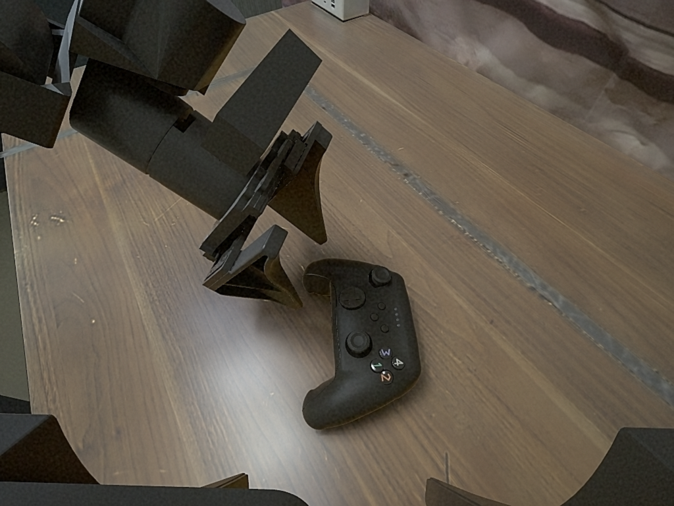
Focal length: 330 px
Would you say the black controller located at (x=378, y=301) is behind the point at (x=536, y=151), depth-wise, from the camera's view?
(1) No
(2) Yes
(1) No
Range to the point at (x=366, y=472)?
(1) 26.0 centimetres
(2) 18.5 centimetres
(1) 26.0 centimetres
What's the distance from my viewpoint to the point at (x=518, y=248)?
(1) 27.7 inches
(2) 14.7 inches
(2) 14.7 inches
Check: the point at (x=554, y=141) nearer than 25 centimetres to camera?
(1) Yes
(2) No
(2) No
